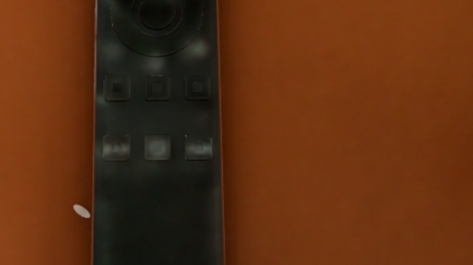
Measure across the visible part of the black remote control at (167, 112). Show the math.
True size ≈ 3.4 cm
Opposite edges: (93, 112), (220, 112)
Size in the image = 220 - 93 = 127 px
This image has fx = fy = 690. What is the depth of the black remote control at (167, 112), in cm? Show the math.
Distance from the camera = focal length × true size / size in the image = 690 × 3.4 / 127 = 18.5 cm
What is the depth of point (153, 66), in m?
0.185
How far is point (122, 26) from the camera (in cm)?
18.7
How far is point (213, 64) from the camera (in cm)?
18.5
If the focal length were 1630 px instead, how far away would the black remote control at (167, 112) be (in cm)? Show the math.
Distance from the camera = focal length × true size / size in the image = 1630 × 3.4 / 127 = 43.6 cm
